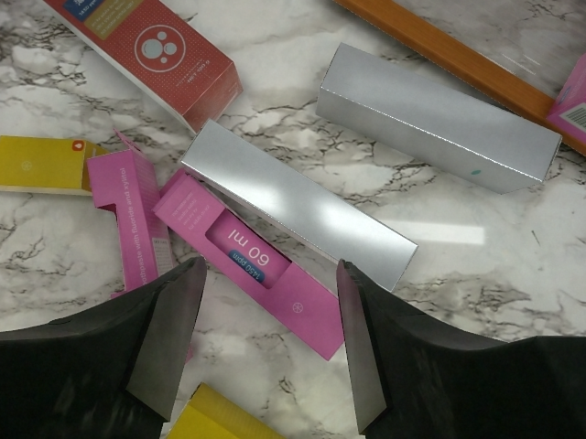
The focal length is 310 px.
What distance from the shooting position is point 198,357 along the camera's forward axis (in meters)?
0.241

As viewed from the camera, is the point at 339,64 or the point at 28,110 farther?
the point at 28,110

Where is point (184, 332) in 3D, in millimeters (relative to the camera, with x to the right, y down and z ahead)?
(-43, 45, 123)

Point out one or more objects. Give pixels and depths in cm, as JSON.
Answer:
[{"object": "pink toothpaste box", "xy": [195, 208], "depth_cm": 22.0}, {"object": "silver toothpaste box", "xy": [472, 131], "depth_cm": 21.7}]

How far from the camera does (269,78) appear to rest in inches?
10.47

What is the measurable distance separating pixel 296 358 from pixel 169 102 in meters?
0.210

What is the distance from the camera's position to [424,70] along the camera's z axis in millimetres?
268

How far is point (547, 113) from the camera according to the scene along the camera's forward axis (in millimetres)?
239

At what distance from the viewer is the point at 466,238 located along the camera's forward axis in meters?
0.253

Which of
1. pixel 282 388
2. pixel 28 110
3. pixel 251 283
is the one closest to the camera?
pixel 251 283

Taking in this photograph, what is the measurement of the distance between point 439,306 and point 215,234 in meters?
0.183

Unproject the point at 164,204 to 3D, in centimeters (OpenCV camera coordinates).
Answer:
(-9.0, -1.1, 22.0)

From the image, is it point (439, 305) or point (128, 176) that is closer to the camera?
point (128, 176)

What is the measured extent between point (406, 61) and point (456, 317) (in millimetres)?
217

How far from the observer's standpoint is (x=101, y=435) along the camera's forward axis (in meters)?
0.074

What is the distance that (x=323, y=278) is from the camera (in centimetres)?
24.9

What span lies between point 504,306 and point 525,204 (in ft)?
0.281

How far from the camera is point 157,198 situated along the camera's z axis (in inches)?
9.64
